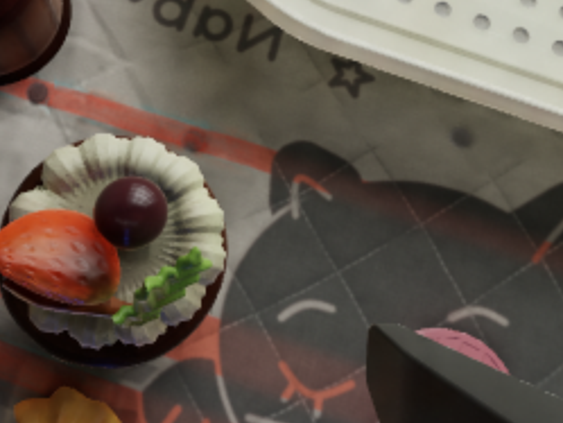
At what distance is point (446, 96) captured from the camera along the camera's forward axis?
21.8 cm

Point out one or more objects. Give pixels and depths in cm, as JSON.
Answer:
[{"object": "strawberry topped cake", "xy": [91, 222], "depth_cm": 12.6}]

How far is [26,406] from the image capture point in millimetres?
171

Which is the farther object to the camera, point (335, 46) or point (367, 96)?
point (367, 96)

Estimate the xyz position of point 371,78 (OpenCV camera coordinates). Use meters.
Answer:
(0.034, -0.054, 0.213)

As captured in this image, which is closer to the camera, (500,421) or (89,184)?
(500,421)

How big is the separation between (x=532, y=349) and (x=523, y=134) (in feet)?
0.256

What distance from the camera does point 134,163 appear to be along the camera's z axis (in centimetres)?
13.4

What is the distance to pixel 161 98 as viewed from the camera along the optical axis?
0.195m

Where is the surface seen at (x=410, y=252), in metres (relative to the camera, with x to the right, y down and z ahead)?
(0.044, 0.013, 0.208)

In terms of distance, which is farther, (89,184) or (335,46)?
(335,46)

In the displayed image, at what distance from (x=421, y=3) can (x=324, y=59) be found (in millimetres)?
45

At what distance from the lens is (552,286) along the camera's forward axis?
21.8 cm

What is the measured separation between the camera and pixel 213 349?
0.190 m

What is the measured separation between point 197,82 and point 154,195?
86 mm

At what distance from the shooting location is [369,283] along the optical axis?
0.669 ft

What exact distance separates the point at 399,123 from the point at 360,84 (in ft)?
0.068

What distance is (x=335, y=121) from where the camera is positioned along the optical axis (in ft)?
0.682
